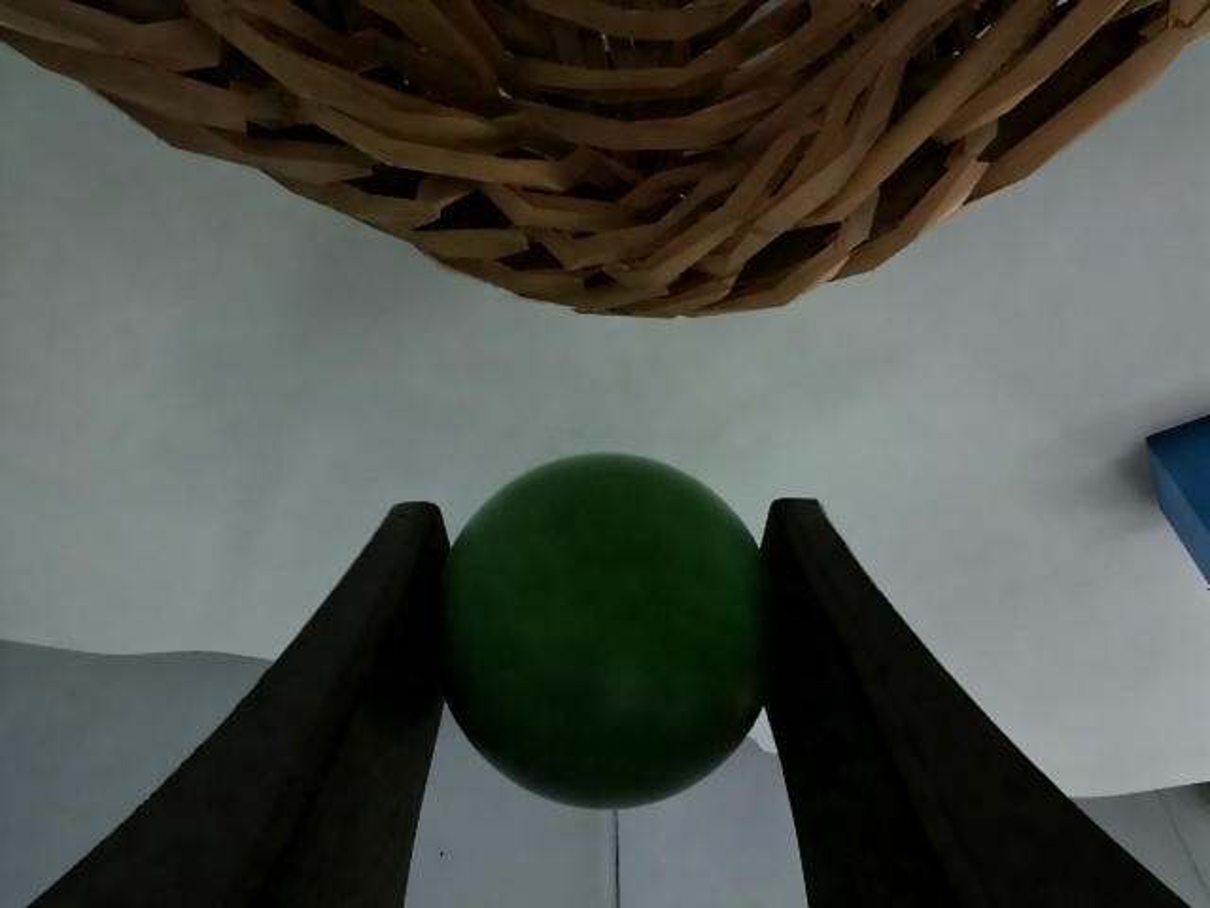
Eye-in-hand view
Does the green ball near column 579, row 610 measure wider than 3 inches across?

No

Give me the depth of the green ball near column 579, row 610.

About 0.064 meters from the camera.

